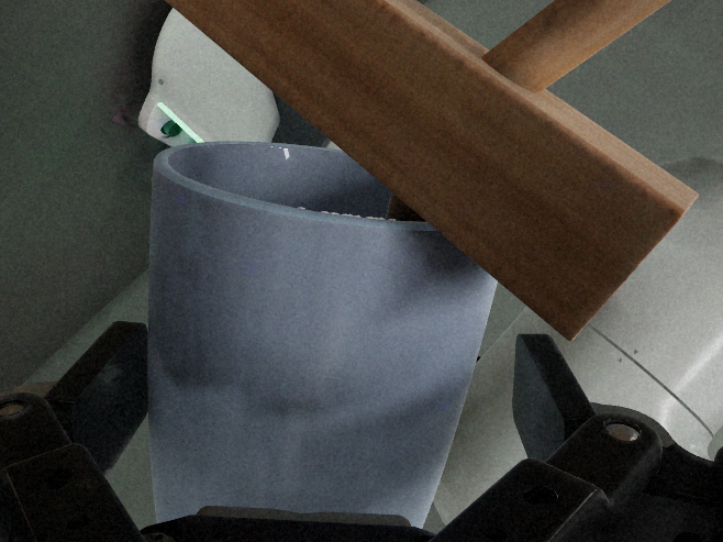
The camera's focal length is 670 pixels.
[request] What is the separation between the fingertips and the surface at (108,31)? Spell it out.
[reply] three hundred thirty-seven millimetres
[request] Looking at the wrist feed, should the fingers be moved up or down to point at the surface at (0,9)?
[reply] up
[request] Which side of the fingers is the surface at (0,9) on, and how far over? Spell it out.
[reply] left: two hundred two millimetres
[request] How far must I push the gripper forward so the fingertips line up with the surface at (0,9)? Spell it out.
[reply] two hundred seventeen millimetres
